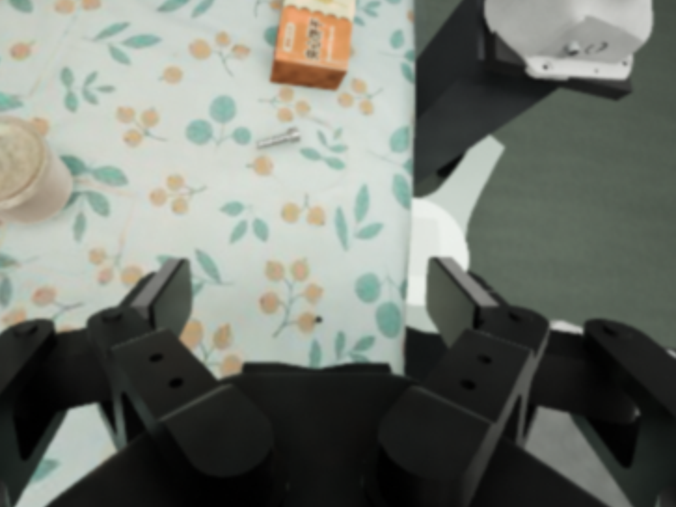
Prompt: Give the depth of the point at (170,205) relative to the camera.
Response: 15.3in

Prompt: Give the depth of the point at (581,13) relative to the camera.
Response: 18.3in

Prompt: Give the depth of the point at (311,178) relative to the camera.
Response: 17.4in

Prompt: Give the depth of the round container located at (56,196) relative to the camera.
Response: 13.1in

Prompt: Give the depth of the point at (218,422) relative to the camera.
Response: 2.4in

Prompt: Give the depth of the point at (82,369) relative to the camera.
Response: 3.7in

